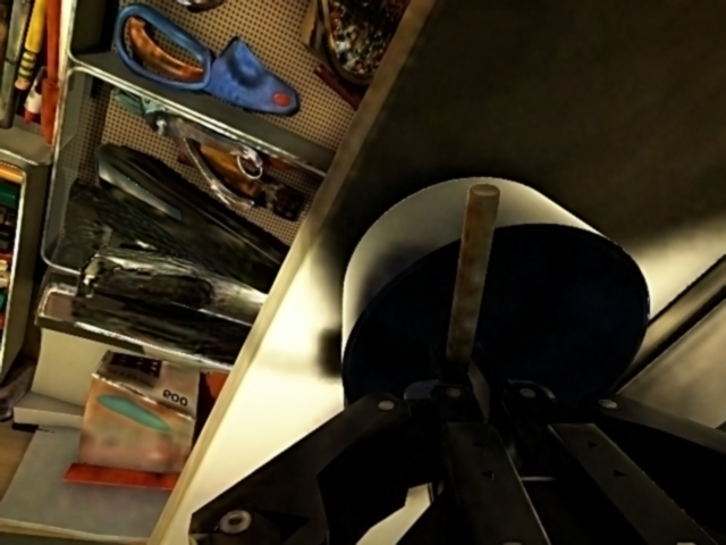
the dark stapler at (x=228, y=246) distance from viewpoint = 35.0 cm.
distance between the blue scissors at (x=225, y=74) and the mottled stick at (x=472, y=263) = 25.0 cm.
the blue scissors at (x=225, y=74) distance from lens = 30.1 cm.
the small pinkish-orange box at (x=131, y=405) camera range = 39.4 cm.
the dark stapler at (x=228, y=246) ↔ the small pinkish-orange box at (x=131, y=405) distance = 17.2 cm.
